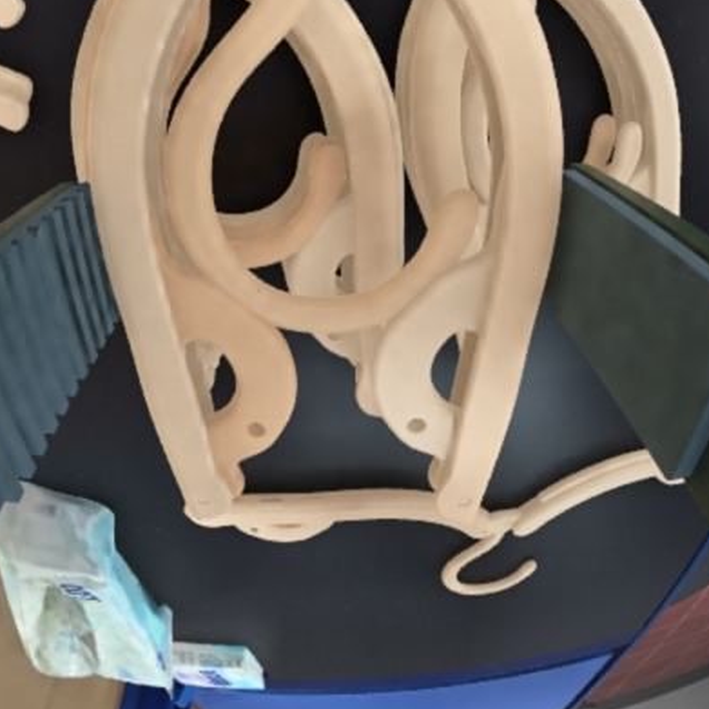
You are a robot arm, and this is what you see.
1. Tell me the along-axis distance from the gripper's tips to the light blue tissue pack at (x=78, y=615).
2 cm
2. What's the sideways correction so the jaws line up with the light blue tissue pack at (x=78, y=615)?
11 cm left
3. Please report the distance between the lens and the surface at (x=495, y=610).
26 cm
4. In the tool frame, what's the up/down move from the current aim to the surface at (x=347, y=370)?
7 cm down
5. Along the approach direction, how far is the surface at (x=347, y=370) past the fingertips?
6 cm
6. Which side of the fingers is the surface at (x=495, y=610) on, and how far over?
10 cm right
7. Along the hand's up/down axis, how far is the light blue tissue pack at (x=78, y=615) from the gripper's pointing line?
19 cm down
